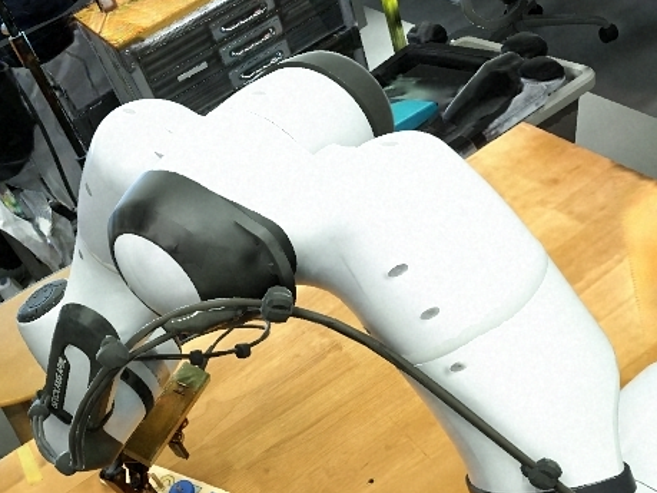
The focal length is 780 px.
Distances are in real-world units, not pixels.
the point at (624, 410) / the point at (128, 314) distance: 14.5 in
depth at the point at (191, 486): 41.8 in
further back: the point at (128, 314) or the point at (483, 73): The point at (483, 73)
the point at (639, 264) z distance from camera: 46.7 in
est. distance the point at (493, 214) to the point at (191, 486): 30.7 in
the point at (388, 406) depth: 43.6 in
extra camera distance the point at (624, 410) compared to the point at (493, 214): 3.9 in
